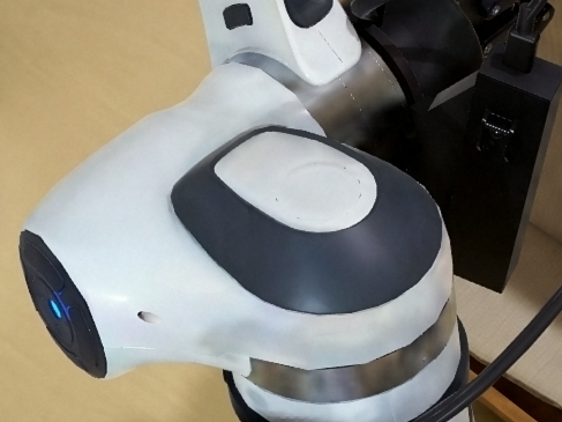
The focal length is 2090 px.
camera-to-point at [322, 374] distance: 80.8 cm
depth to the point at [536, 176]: 90.0 cm
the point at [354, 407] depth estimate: 81.9 cm
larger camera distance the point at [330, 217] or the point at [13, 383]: The point at [13, 383]
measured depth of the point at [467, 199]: 91.5 cm
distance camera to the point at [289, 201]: 80.9 cm
